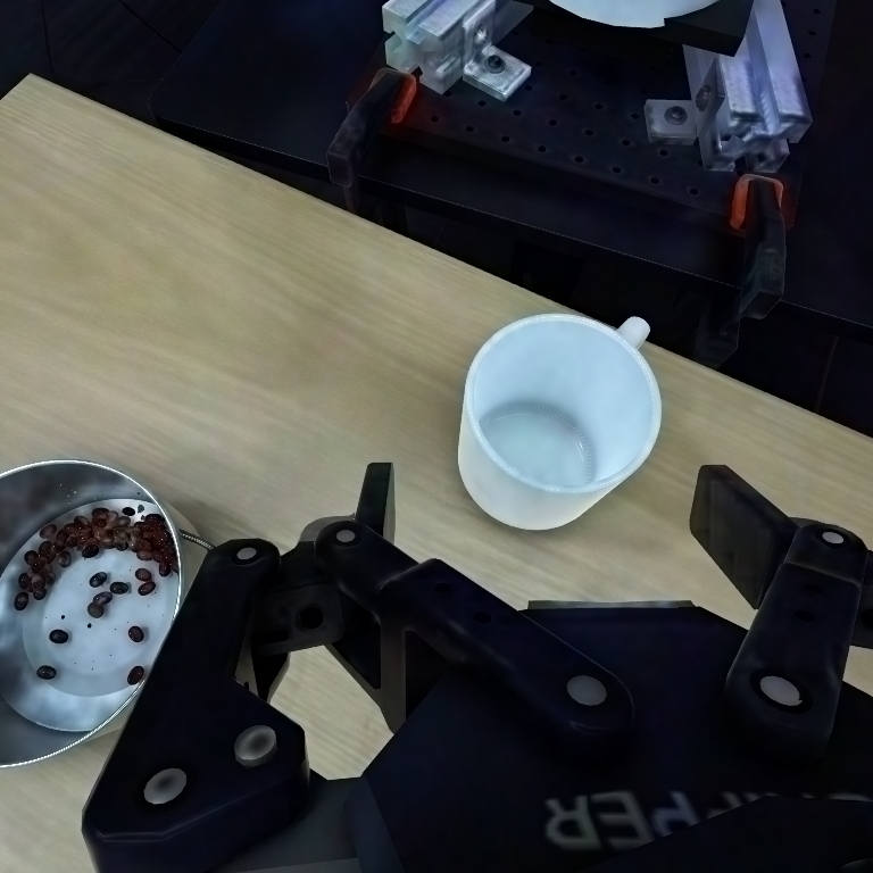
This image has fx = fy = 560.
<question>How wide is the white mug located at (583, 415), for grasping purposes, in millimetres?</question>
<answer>The white mug located at (583, 415) is approximately 78 millimetres in width.</answer>
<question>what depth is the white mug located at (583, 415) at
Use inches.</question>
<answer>In camera coordinates, the white mug located at (583, 415) has a depth of 11.7 inches.</answer>
